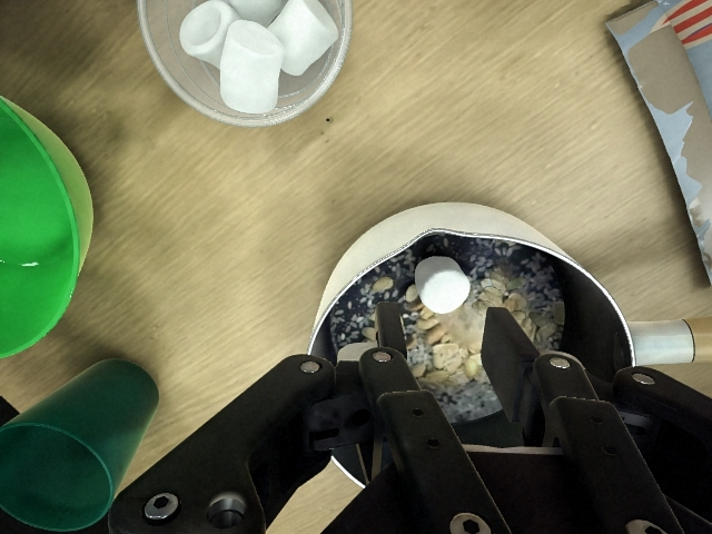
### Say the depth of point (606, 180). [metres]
0.280 metres

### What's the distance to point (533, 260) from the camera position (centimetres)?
29.2 centimetres

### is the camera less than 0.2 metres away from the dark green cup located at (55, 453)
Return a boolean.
false

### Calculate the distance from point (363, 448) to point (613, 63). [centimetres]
24.9 centimetres

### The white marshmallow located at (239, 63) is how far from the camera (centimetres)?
21.4 centimetres

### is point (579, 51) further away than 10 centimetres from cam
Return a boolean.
true

